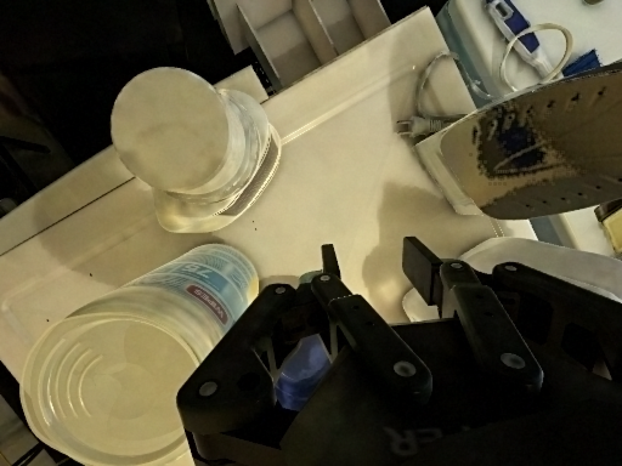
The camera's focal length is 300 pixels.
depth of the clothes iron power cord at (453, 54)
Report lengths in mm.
365 mm
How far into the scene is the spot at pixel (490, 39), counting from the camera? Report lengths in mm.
445 mm
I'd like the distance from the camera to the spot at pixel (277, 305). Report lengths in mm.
108 mm
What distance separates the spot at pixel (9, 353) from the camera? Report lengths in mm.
371 mm
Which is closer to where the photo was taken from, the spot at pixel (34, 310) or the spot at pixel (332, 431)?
the spot at pixel (332, 431)
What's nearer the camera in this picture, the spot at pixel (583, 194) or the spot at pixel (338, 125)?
the spot at pixel (583, 194)
